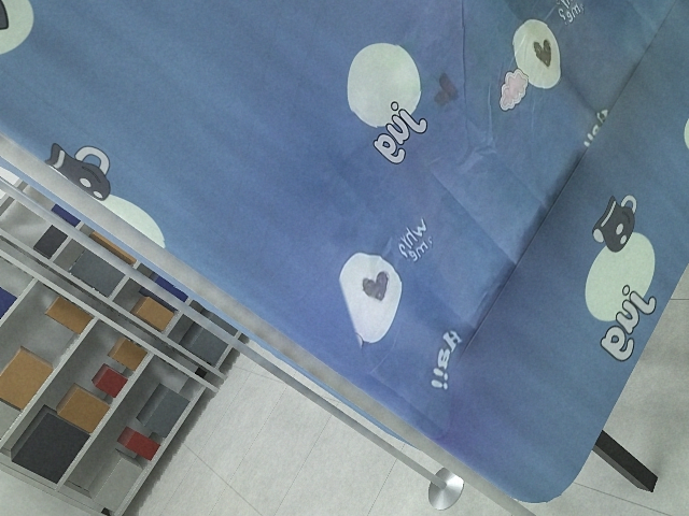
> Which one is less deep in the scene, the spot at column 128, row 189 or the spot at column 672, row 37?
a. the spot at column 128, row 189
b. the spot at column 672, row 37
a
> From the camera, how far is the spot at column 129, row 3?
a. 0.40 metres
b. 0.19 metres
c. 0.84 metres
c
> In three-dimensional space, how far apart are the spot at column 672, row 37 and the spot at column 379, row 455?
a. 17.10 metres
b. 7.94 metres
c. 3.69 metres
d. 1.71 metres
d
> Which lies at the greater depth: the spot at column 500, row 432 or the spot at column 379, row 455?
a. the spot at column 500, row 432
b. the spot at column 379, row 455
b
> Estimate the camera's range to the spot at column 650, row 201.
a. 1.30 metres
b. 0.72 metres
a
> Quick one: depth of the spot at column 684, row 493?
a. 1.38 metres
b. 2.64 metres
a
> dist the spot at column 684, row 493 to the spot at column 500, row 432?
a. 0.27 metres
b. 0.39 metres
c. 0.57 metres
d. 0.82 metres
c
